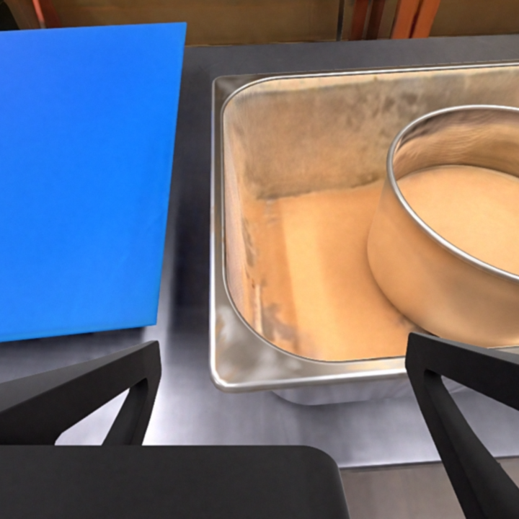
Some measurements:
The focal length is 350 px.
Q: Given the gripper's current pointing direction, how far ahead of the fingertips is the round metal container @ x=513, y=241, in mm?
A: about 232 millimeters
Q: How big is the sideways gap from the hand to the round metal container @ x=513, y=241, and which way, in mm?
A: right: 243 millimeters
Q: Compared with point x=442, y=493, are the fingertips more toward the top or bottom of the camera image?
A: top
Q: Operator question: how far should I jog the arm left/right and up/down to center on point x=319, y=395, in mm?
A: right: 35 millimeters, then down: 109 millimeters
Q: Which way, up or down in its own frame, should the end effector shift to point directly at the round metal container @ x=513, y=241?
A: down
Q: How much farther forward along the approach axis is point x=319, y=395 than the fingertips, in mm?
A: about 115 millimeters
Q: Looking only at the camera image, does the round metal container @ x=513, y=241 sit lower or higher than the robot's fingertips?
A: higher
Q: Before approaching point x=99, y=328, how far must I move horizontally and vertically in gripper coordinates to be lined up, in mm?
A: left: 137 millimeters, then down: 65 millimeters
